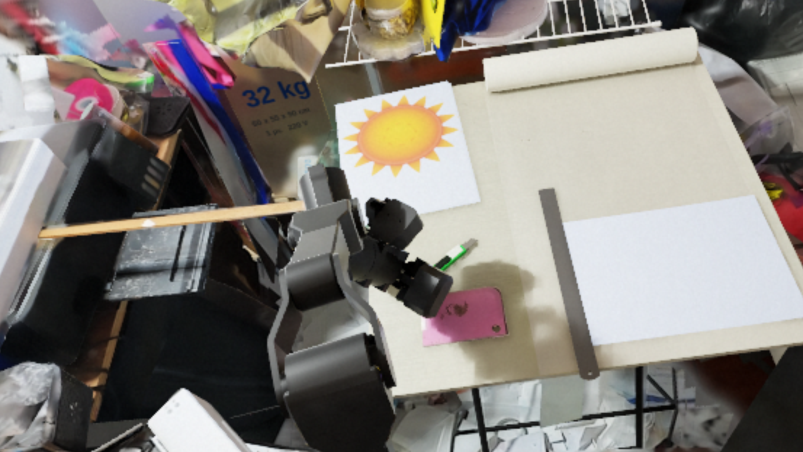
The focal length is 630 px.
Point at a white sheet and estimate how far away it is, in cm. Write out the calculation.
Location: (731, 250)
Opposite edges: (578, 285), (782, 255)
Size in the image = sqrt((782 - 578)^2 + (285 - 255)^2) = 206 px
Actual size ≈ 28.7 cm
Depth = focal length * actual size / size in the image = 630 * 28.7 / 206 = 87.8 cm
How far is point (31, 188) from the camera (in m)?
0.913
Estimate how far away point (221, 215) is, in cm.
90.3
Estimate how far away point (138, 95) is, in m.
1.230
